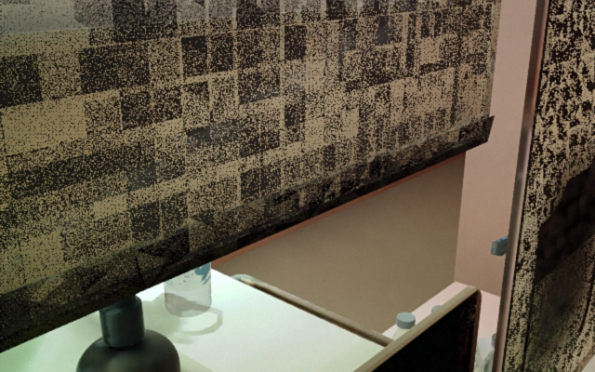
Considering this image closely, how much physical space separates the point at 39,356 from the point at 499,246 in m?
0.584

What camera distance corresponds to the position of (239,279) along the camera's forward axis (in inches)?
40.62

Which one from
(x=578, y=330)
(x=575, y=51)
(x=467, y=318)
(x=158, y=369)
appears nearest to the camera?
(x=158, y=369)

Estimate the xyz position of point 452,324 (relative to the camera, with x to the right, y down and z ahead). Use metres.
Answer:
(0.154, 0.137, 0.648)

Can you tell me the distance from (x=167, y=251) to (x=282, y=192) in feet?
0.300

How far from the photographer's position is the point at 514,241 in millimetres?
729

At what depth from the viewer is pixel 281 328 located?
33.17 inches

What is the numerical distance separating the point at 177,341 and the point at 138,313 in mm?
380

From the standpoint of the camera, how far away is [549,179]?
2.590ft

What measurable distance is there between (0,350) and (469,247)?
1.645 m

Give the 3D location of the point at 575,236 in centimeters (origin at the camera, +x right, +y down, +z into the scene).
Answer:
(39.3, 7.2, 91.8)

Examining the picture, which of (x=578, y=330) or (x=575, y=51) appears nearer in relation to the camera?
(x=575, y=51)

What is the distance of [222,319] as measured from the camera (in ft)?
2.832

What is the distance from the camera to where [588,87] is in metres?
0.788

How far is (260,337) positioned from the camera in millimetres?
824

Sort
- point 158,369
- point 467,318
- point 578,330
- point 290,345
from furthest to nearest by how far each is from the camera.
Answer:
1. point 578,330
2. point 290,345
3. point 467,318
4. point 158,369

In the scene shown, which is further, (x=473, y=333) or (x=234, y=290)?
(x=234, y=290)

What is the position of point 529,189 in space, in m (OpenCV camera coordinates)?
(0.265, 0.004, 0.744)

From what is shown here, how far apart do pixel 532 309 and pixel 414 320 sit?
0.355m

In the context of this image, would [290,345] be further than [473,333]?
Yes

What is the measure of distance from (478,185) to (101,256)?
5.044ft

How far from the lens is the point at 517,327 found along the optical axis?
31.18 inches

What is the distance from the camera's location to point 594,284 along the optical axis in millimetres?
1028
